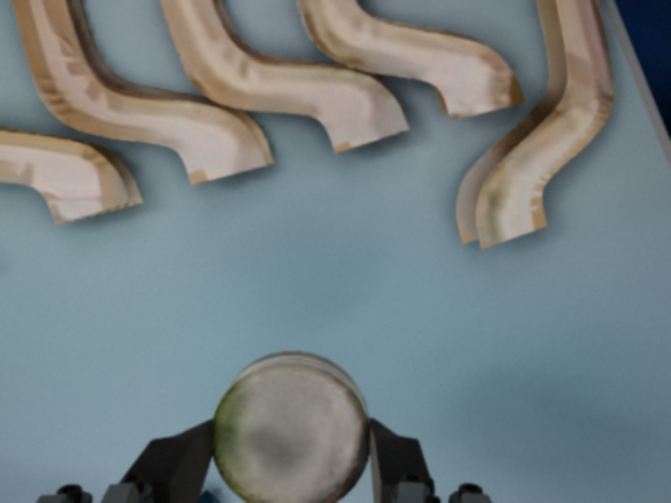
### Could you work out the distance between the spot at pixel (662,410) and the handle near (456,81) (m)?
0.197

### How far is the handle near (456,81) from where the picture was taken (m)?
0.264

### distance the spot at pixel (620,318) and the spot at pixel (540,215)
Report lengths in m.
0.072

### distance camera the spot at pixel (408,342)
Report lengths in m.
0.284

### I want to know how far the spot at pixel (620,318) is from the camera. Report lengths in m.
0.289

